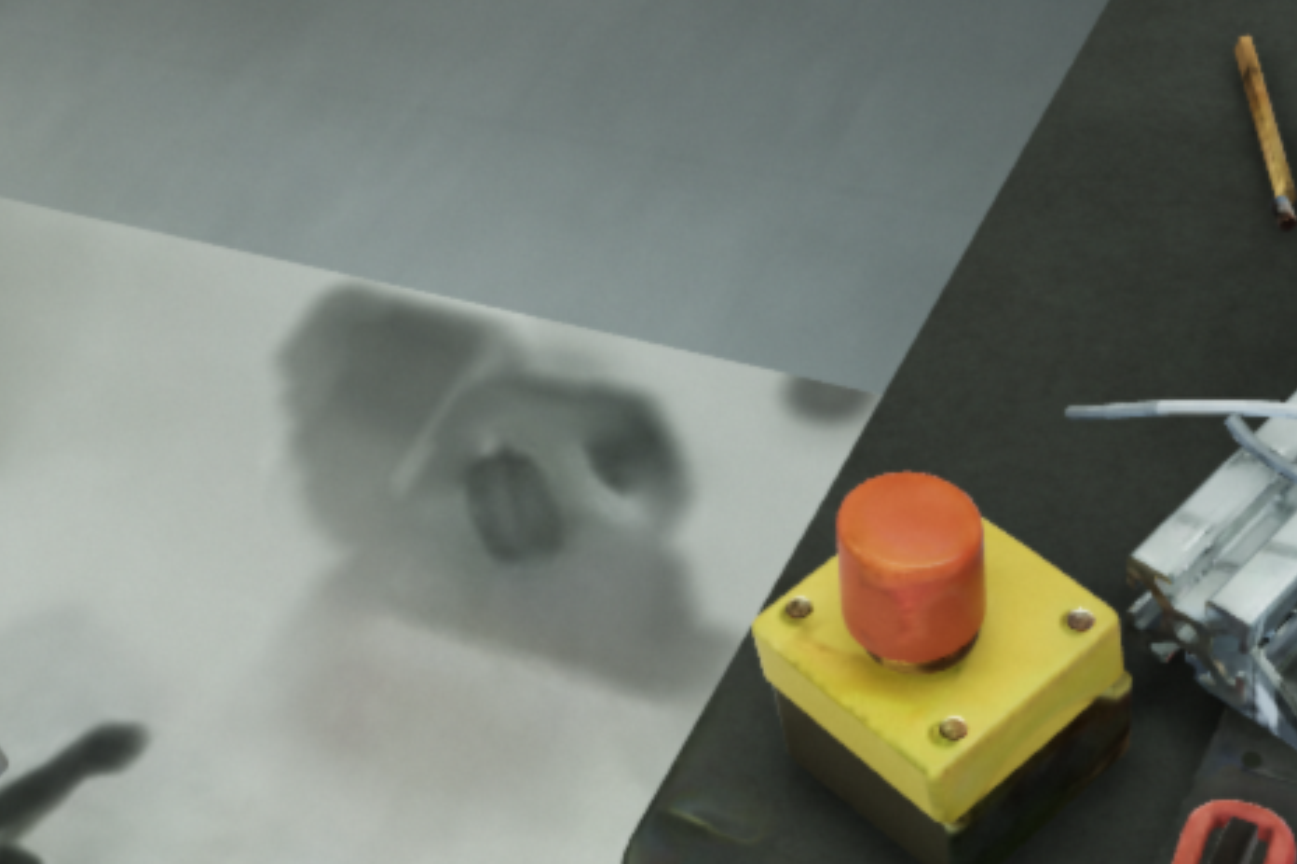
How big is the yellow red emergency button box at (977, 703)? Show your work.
Physical size ≈ 9.8 cm
Edges: (813, 573), (1084, 789)
Size in the image = √((1084 − 813)² + (789 − 573)²) = 347 px
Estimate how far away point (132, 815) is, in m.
1.483
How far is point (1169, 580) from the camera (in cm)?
56.0
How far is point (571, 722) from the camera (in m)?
1.489
